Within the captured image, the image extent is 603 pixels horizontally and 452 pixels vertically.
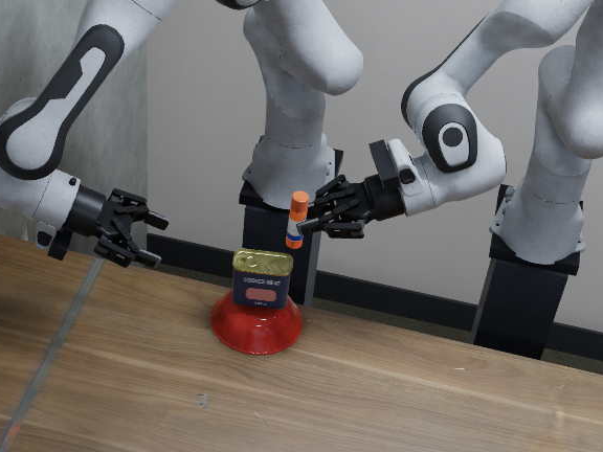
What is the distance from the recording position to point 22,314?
2.013m

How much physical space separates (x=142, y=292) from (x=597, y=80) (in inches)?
34.37

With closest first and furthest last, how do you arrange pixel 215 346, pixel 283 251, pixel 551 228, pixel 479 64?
1. pixel 479 64
2. pixel 215 346
3. pixel 551 228
4. pixel 283 251

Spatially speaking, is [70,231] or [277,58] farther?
[277,58]

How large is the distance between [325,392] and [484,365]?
0.293 metres

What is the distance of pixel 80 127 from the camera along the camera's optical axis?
2.546 m

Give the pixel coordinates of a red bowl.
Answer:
[252, 328]

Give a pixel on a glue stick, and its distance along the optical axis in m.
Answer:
(293, 217), 1.851 m

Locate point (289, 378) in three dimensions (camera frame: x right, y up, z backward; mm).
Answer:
(-20, -258, -1958)

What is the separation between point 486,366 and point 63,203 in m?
0.779

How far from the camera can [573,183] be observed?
2.092m

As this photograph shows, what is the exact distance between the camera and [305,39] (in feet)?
6.479

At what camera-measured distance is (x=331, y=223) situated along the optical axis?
1.839 metres

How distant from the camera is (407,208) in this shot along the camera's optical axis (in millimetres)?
1840

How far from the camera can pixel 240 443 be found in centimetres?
184.8

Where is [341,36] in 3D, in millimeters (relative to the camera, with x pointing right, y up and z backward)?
(70, 331, -2011)

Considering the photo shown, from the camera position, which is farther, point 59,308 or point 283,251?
point 283,251

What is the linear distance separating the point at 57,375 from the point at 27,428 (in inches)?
4.57

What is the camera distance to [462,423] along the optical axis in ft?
6.292
